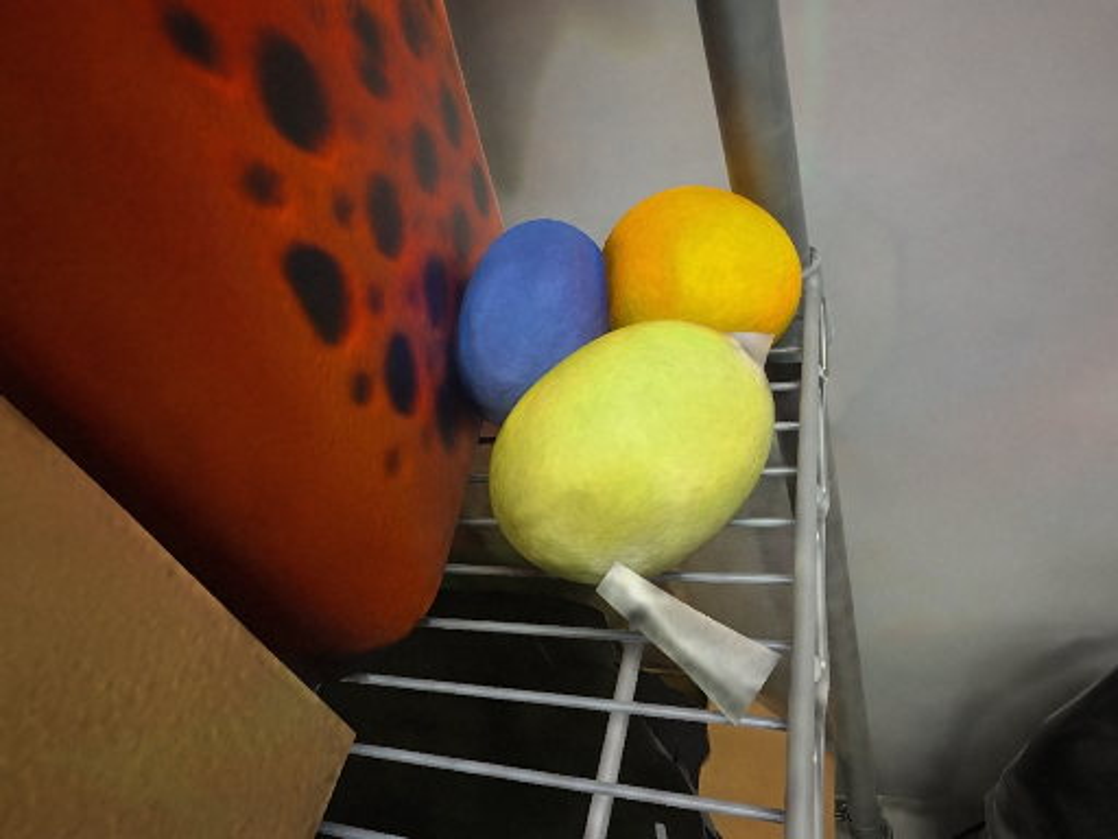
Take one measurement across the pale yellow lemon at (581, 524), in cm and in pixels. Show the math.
Physical span ≈ 6.1 cm
Endpoints: (497, 526), (731, 521)
Span in pixels = √((731 - 497)² + (526 - 521)²) = 234 px
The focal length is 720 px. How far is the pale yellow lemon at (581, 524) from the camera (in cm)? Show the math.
Depth = focal length × physical span / span in pixels = 720 × 6.1 / 234 = 18.8 cm
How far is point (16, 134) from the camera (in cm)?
10.2
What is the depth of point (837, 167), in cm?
32.7
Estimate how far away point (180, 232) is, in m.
0.123
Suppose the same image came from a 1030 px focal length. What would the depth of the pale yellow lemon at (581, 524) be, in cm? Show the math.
Depth = focal length × physical span / span in pixels = 1030 × 6.1 / 234 = 26.9 cm
